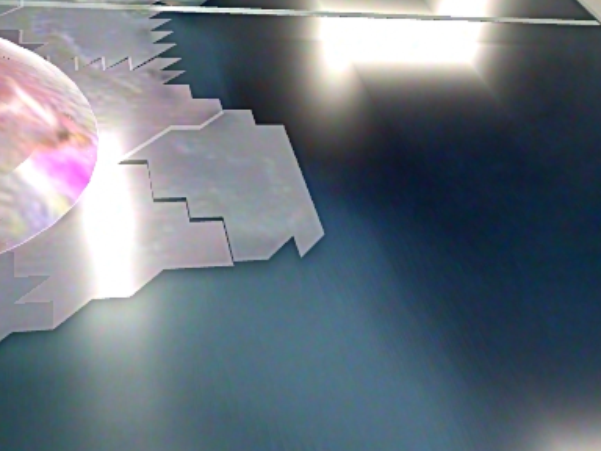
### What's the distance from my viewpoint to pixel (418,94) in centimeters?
20.1

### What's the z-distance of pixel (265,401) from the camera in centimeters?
12.3

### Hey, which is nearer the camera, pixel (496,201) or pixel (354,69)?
pixel (496,201)

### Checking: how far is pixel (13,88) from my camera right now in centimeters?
15.9

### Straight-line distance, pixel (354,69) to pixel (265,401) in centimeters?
10.7

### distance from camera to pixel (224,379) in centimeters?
12.5

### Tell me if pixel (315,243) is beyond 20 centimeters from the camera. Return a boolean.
False

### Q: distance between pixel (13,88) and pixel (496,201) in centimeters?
10.0

